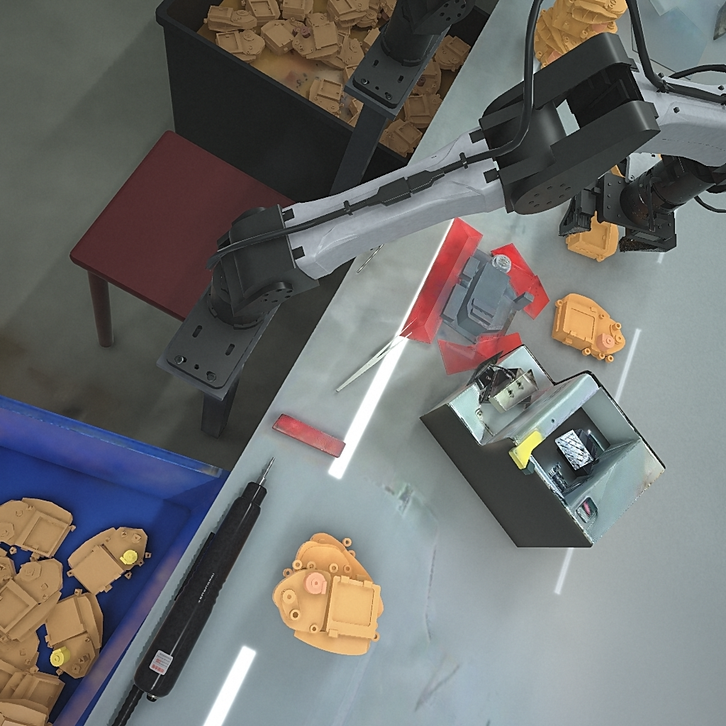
Prompt: Give me the range from the camera to the screw feeder machine at (522,468).
Response: 0.580 m

Prompt: How distant is the black electric screwdriver at (193,590) from the grey jig at (487,283)?
Response: 0.480 m

Prompt: What's the z-distance of the red rectangular bar at (288,429) from the camera?
Response: 0.669 m

Prompt: Say the depth of the grey jig at (487,283).
Response: 0.756 m

